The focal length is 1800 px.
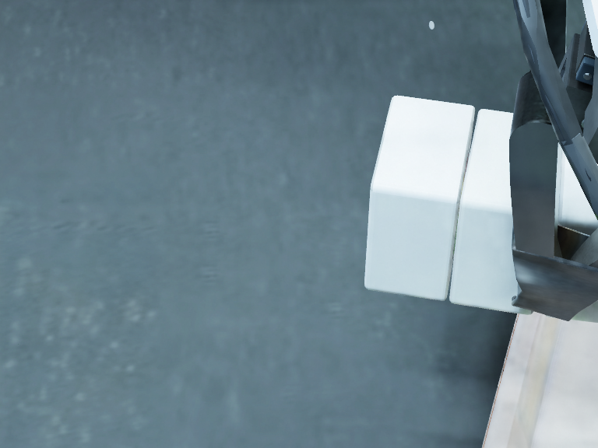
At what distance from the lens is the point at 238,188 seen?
22.79 inches

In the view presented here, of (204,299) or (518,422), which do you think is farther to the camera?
(204,299)

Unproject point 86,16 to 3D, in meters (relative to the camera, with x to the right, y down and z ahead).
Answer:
(-0.076, -0.074, 0.642)

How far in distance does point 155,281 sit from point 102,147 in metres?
0.064

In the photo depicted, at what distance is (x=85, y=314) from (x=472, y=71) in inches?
6.74

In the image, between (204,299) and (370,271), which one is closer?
(370,271)

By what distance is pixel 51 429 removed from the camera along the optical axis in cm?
50.5

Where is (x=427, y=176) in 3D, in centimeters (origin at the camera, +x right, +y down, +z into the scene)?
(3.1, -1.1, 43.9)

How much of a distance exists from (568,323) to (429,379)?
0.154 feet

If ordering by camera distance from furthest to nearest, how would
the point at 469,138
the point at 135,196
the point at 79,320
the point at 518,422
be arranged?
the point at 135,196
the point at 79,320
the point at 518,422
the point at 469,138

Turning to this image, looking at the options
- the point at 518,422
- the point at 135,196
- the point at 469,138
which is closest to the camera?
the point at 469,138

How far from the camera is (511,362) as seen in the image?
20.11 inches

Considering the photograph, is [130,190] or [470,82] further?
[470,82]

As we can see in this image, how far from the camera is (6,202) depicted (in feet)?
1.875

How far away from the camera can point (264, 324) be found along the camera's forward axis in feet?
1.759

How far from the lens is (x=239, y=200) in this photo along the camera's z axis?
57.5 cm

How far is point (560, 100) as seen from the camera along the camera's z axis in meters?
0.312

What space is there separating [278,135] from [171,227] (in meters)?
0.056

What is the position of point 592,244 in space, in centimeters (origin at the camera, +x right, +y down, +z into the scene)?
(6.9, 0.5, 42.3)

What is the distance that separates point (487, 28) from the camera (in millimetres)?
643

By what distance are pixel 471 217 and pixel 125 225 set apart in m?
0.161

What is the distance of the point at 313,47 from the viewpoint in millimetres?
632

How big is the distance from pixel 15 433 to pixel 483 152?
6.19 inches
